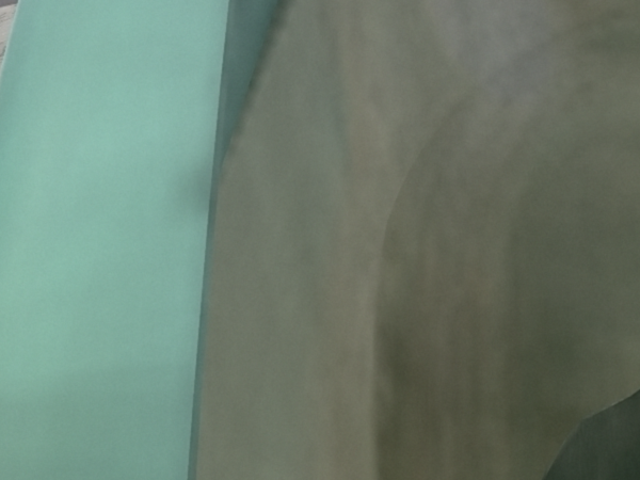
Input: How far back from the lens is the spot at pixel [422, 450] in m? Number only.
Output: 0.236
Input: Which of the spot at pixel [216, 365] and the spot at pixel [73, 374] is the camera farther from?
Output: spot at pixel [216, 365]
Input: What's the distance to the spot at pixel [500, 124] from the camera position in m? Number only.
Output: 0.333
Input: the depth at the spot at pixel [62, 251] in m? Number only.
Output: 0.072
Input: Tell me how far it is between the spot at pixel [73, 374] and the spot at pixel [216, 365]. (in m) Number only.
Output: 0.086
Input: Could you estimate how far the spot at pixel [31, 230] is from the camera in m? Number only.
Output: 0.074
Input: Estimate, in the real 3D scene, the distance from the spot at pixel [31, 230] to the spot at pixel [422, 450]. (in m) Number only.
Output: 0.171
